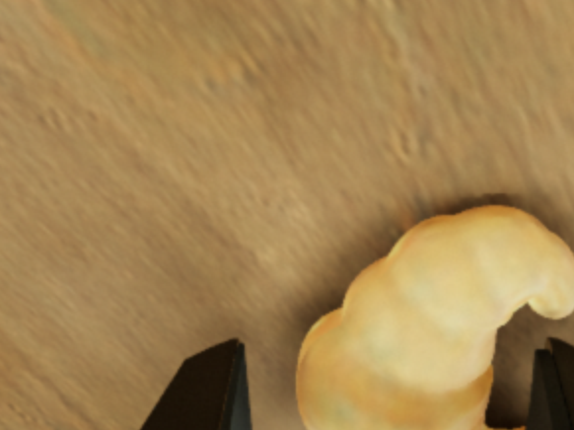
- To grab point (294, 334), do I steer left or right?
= left
